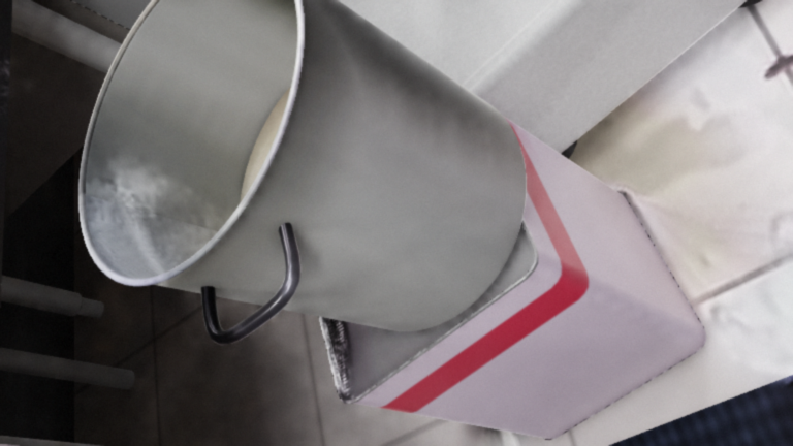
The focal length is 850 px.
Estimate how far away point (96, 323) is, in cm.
183.5
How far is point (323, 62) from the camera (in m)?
0.552
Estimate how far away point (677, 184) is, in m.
1.030
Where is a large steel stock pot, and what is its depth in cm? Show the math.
Location: (195, 120)
Endpoints: (79, 172), (525, 172)
Span in pixels = 525 − 79 = 446 px
Real span ≈ 36.5 cm
Distance from the camera = focal length × real span ÷ span in pixels = 850 × 36.5 ÷ 446 = 69.6 cm
